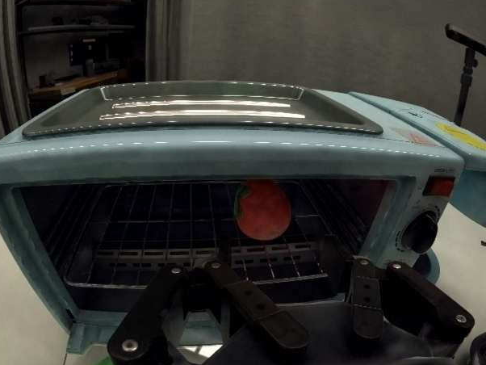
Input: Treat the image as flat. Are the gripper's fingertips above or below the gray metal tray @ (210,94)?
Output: The gripper's fingertips appear below the gray metal tray @ (210,94) in the image.
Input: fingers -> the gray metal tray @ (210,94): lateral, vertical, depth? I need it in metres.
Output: The move is 0.050 m to the left, 0.107 m up and 0.104 m forward.
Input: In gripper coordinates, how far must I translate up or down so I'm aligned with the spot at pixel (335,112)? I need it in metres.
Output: In the end effector's frame, the vertical correction needed to align with the spot at pixel (335,112) is 0.090 m up.
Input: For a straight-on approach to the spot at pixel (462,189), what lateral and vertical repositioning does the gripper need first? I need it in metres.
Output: Shift it 0.196 m to the right and 0.035 m up.
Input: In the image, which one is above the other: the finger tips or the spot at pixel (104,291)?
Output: In the image, the finger tips are above the spot at pixel (104,291).
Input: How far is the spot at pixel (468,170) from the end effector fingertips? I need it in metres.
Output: Distance is 0.204 m.
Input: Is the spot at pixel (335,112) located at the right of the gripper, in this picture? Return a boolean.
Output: true
